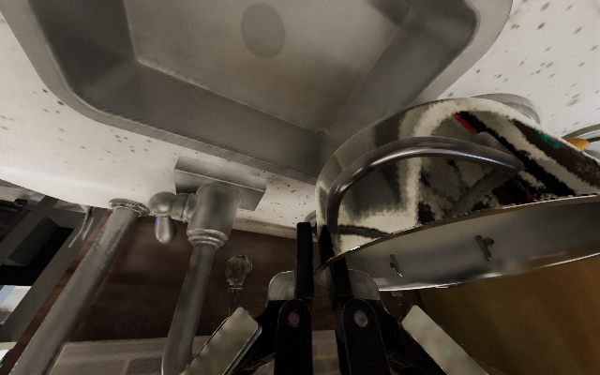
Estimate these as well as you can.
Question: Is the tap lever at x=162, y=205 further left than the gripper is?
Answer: yep

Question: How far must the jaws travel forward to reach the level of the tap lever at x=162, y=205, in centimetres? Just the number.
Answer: 5.1

